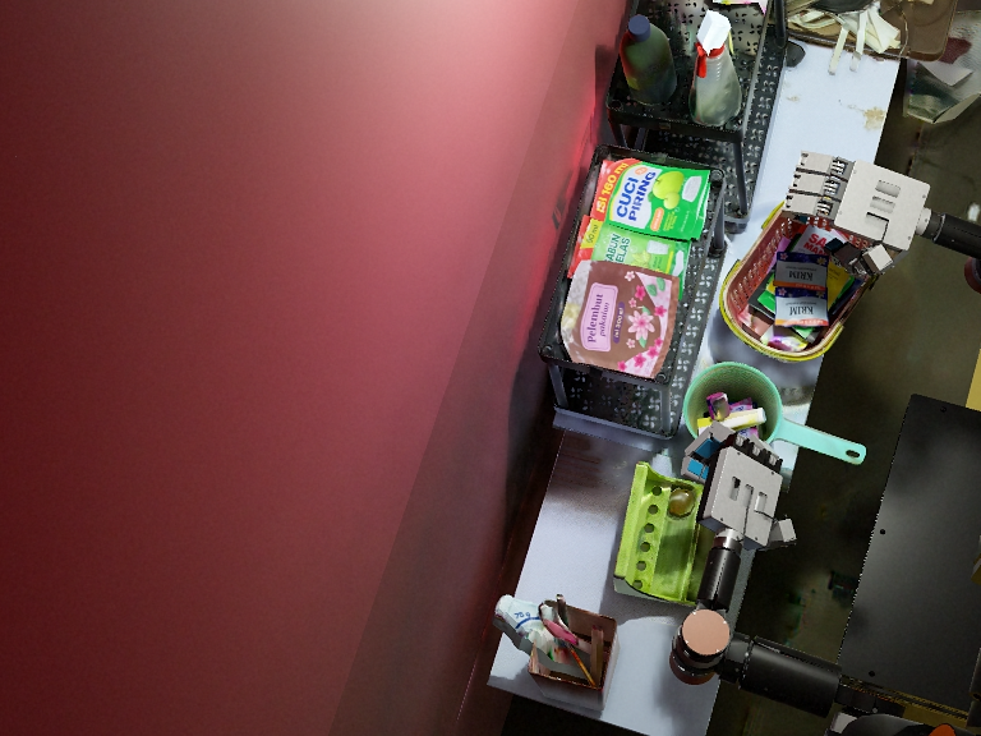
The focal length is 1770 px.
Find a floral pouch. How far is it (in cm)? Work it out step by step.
Pixel: (603, 321)
Edges: (566, 305), (673, 328)
Apparent span = √((673 − 566)² + (328 − 305)²) = 109 px
Physical span ≈ 16.2 cm
Distance from the camera = focal length × physical span / apparent span = 1770 × 16.2 / 109 = 263.1 cm
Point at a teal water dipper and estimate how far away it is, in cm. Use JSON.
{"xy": [742, 375], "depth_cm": 276.1}
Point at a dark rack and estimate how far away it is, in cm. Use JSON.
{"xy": [556, 355], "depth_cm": 261.0}
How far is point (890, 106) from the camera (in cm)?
371.1
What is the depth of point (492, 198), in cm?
224.2
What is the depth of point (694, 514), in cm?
278.3
